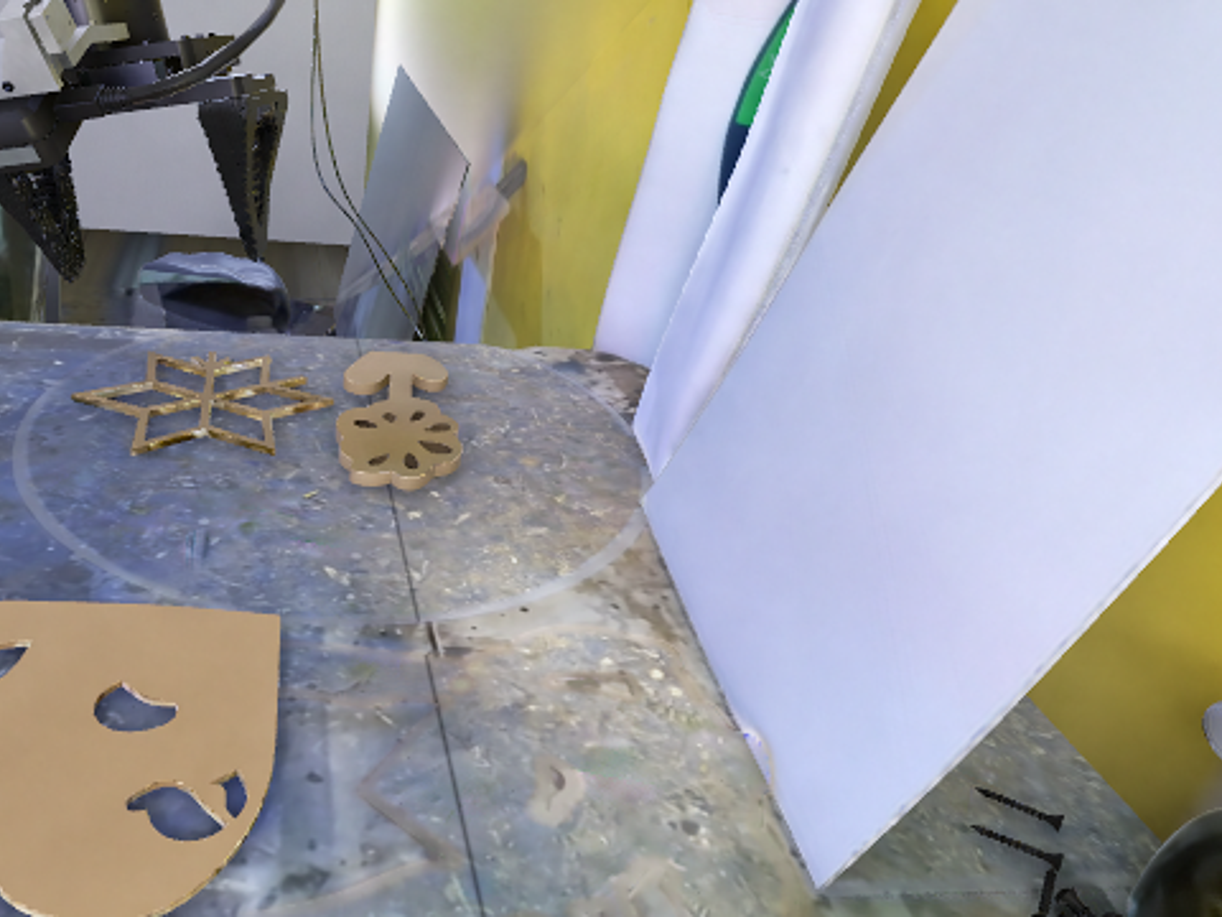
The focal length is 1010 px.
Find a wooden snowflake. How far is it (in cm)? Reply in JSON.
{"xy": [212, 365], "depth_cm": 70.2}
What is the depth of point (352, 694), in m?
0.45
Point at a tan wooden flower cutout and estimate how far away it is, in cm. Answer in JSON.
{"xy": [367, 447], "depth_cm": 62.3}
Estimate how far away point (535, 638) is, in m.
0.50
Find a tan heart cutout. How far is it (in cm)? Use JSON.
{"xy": [110, 864], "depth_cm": 35.0}
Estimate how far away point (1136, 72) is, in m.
0.40
